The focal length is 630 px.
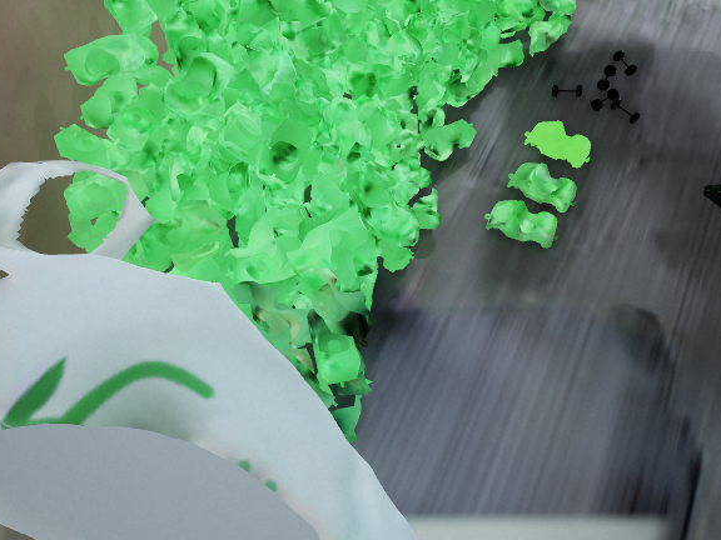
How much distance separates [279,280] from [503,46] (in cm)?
36.6

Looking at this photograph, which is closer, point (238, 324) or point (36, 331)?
point (36, 331)

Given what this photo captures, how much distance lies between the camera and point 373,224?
1.591ft

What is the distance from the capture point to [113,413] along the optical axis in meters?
0.22

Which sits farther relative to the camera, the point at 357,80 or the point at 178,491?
the point at 357,80

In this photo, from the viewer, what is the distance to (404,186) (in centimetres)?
52.1

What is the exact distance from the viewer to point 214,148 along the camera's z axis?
19.42 inches

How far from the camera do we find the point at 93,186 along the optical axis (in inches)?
18.16

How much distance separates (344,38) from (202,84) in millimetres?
156

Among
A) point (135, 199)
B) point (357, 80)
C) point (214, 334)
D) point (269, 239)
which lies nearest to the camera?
point (214, 334)

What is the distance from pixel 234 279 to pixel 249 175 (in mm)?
78

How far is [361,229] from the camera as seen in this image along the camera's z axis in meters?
0.42

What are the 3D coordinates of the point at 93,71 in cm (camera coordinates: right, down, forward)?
(-21.3, -15.8, 49.5)

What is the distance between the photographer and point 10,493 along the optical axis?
232 millimetres

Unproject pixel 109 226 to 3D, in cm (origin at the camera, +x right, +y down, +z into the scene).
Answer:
(-19.1, -3.3, 47.4)

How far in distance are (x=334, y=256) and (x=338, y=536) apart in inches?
8.64

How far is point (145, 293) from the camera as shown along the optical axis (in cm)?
25.4
